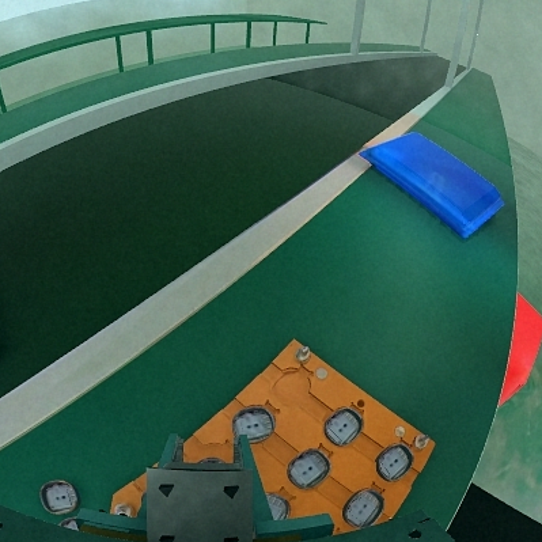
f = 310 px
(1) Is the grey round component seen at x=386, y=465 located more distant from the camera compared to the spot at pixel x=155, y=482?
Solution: Yes
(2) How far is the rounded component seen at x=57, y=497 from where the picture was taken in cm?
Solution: ~14.2cm
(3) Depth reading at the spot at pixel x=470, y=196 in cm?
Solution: ~39.8cm
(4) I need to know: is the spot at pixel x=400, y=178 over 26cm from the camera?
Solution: Yes
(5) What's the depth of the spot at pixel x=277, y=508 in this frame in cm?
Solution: ~16.4cm
